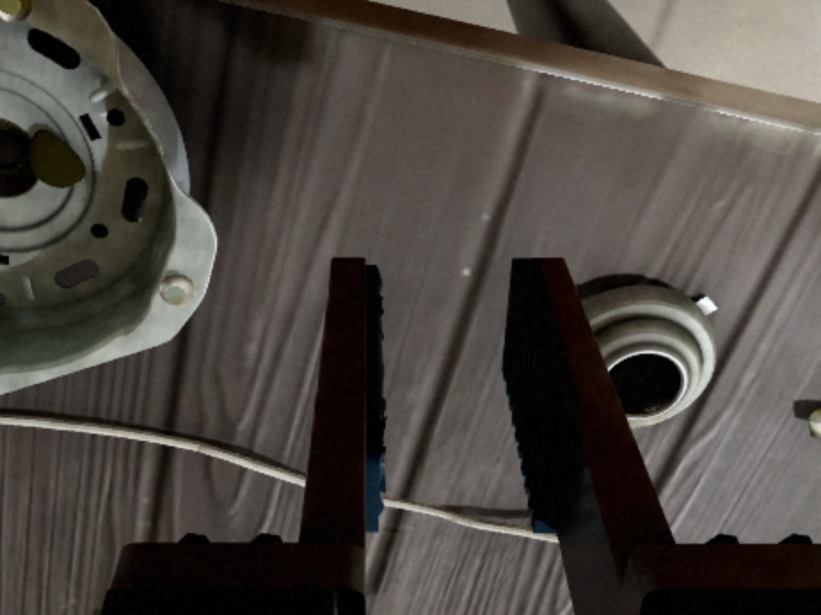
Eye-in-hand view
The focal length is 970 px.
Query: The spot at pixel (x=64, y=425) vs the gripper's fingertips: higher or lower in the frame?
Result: Lower
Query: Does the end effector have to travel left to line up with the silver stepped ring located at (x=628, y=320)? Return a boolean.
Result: False
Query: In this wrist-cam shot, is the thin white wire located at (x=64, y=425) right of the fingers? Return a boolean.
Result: False
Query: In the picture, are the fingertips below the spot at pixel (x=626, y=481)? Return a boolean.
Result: False
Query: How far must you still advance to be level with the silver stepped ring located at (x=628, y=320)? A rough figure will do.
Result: 5cm
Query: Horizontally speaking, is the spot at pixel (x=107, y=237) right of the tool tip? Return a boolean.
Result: False
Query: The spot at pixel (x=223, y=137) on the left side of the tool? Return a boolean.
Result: True
